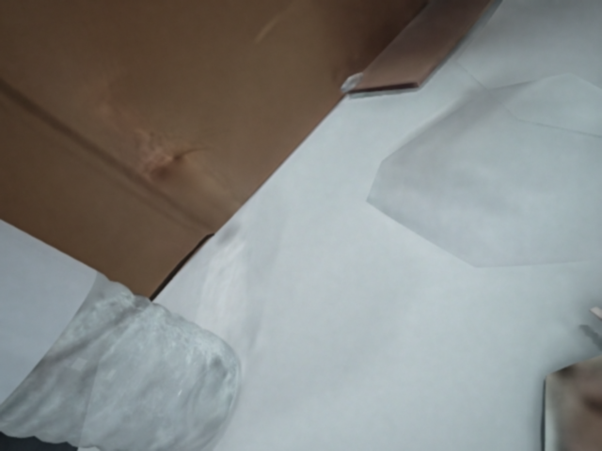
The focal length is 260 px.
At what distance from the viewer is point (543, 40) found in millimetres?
187

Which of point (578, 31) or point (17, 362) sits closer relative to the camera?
point (17, 362)

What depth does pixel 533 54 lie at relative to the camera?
18.3cm

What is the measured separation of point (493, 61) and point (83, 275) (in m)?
0.303

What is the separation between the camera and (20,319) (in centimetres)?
9.1

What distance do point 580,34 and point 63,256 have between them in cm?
32.1

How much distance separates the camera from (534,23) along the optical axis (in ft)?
0.671

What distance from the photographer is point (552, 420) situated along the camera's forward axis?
0.077 meters

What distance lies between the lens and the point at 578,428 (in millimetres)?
74

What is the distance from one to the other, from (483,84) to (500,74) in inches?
0.45

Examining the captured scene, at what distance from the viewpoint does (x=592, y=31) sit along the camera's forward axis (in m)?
0.164

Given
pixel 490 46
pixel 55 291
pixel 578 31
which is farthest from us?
pixel 490 46

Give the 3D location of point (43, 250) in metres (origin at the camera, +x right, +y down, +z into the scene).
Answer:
(-0.107, 0.010, 0.109)

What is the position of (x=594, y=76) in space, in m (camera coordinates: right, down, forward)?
(0.161, -0.082, 0.144)

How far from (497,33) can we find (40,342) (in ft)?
1.182

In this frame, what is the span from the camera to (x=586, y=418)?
0.074 metres
